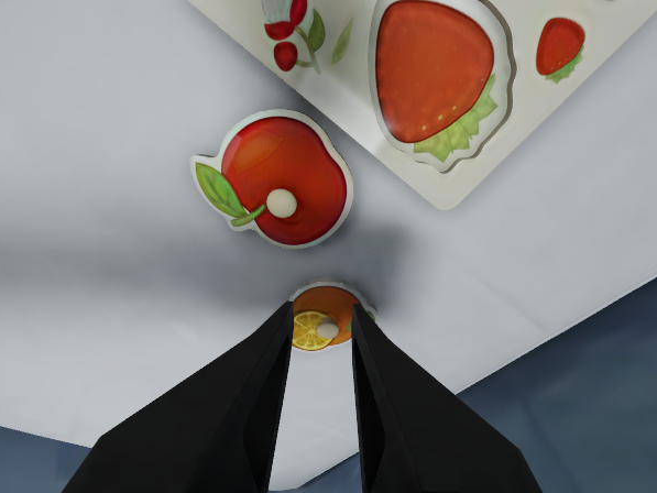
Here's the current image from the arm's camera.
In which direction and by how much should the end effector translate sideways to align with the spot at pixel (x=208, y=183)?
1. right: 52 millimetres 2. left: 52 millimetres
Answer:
2
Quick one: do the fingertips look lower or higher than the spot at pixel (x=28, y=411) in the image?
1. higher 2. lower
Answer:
1
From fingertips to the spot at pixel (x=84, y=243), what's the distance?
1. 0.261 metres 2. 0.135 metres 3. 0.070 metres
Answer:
2
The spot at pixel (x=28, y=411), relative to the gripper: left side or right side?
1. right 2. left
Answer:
2
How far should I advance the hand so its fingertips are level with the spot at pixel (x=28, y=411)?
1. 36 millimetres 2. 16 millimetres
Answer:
1
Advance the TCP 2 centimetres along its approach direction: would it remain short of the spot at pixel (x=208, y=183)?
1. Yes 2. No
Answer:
1
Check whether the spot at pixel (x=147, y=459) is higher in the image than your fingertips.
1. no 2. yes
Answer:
1
